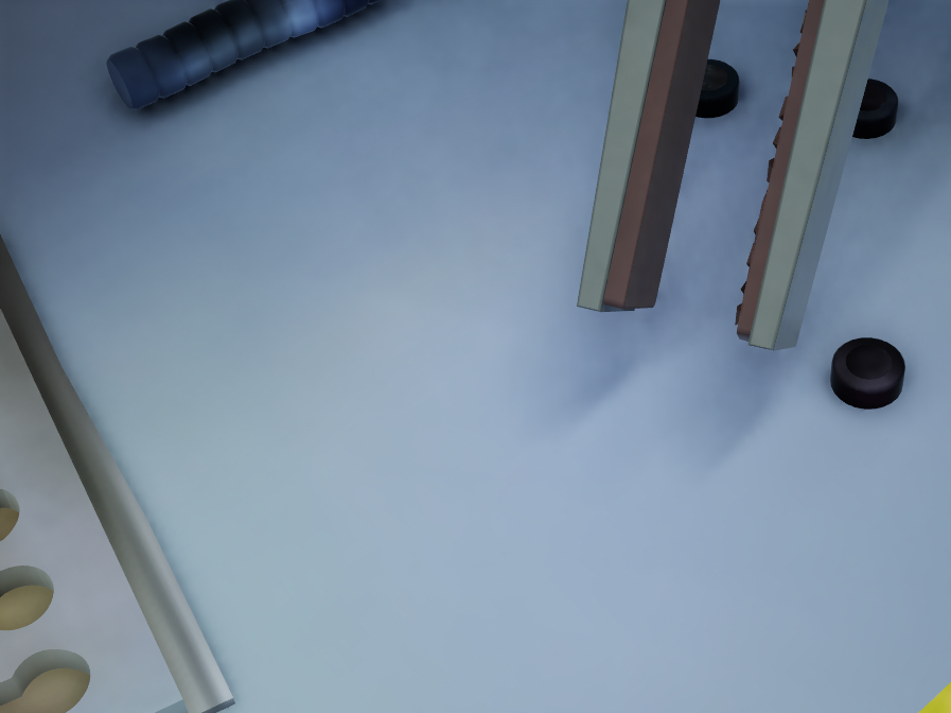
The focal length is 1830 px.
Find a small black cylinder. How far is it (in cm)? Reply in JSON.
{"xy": [873, 381], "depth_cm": 27.1}
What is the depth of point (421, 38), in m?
0.336
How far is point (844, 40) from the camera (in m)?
0.241
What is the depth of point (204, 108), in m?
0.327
